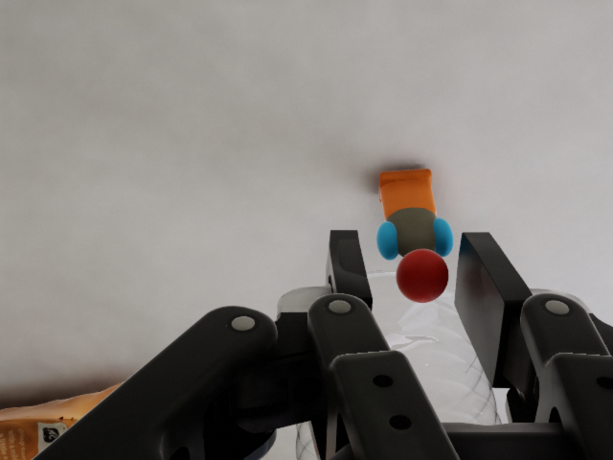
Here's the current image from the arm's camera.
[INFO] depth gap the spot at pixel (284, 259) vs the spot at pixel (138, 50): 2.0 in
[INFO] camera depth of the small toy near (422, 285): 6.3 in
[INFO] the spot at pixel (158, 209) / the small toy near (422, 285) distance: 3.3 in
